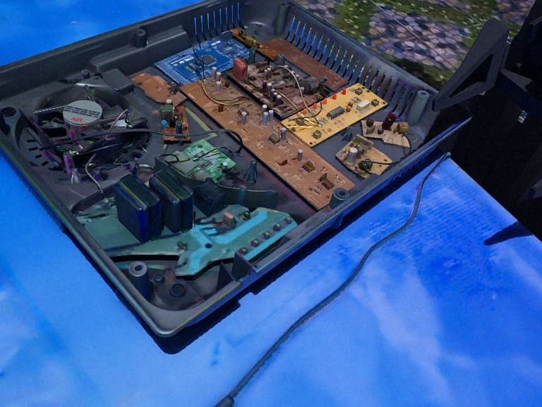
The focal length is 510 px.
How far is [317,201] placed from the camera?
1.430 feet

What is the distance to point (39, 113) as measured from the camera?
0.440 m

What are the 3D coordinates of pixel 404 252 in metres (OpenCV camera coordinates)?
(0.111, 0.041, 0.430)

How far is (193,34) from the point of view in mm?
575

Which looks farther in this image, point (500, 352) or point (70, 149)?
point (70, 149)

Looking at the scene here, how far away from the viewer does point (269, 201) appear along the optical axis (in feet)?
1.394

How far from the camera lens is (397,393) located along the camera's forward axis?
1.142 ft

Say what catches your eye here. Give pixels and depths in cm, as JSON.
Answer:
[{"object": "long brown circuit board", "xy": [257, 136], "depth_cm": 48.2}, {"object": "dark grey cable", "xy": [248, 376], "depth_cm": 33.5}, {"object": "electronic component", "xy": [162, 201], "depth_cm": 37.6}]

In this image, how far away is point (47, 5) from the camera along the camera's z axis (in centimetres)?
61.4

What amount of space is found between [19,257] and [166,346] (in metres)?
0.133

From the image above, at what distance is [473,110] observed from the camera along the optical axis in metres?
1.344

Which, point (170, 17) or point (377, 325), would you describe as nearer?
point (377, 325)

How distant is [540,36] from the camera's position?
0.406m

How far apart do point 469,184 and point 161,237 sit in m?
0.299

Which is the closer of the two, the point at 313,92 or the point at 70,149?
the point at 70,149

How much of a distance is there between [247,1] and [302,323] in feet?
1.322

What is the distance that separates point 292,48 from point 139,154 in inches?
9.42

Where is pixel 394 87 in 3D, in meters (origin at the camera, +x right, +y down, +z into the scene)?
(0.128, -0.121, 0.534)
